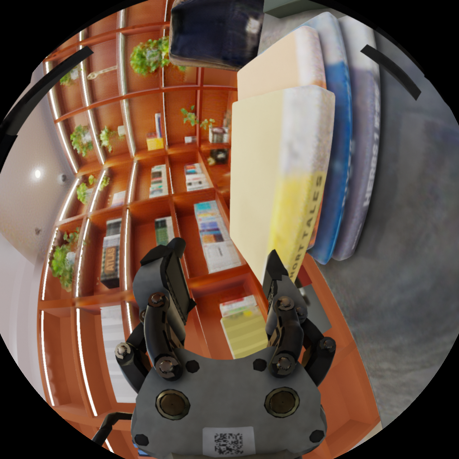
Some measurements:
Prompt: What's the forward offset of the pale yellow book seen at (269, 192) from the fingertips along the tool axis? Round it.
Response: roughly 5 centimetres

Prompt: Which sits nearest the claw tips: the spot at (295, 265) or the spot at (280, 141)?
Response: the spot at (295, 265)

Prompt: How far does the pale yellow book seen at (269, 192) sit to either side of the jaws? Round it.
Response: 4 centimetres right

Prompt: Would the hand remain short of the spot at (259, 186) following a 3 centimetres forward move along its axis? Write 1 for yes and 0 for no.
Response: 1

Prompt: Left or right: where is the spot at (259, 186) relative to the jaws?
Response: right

